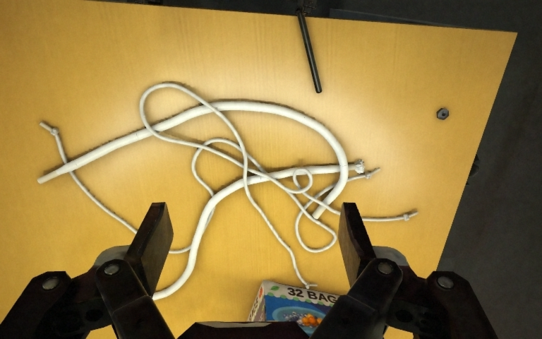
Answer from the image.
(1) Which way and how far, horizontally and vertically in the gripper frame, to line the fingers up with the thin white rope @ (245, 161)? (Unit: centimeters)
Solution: left 3.3 cm and down 18.0 cm
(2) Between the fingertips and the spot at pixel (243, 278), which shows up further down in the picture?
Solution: the spot at pixel (243, 278)
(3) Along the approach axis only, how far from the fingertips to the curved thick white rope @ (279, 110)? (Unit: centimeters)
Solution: 38.6 cm
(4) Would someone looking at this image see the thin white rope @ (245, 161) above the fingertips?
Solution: yes
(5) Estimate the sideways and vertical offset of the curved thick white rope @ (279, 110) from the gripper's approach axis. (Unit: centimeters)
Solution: right 2.0 cm and down 10.1 cm
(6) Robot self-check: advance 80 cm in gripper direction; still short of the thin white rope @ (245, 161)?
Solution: no
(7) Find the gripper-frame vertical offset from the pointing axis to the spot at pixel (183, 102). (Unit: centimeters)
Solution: down 8.9 cm
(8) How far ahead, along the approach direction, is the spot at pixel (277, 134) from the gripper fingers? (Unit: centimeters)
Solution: 39.6 cm
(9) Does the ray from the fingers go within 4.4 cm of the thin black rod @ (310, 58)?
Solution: no
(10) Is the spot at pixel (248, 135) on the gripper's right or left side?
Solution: left
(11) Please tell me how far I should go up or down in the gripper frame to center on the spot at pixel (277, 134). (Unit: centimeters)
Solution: down 14.7 cm
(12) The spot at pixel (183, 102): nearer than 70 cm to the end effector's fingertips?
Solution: yes
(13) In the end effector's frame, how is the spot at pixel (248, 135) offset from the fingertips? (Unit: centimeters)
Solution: left 2.9 cm, down 14.6 cm and forward 39.2 cm
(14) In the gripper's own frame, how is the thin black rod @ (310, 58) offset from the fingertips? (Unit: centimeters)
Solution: right 6.5 cm, down 2.6 cm and forward 40.0 cm
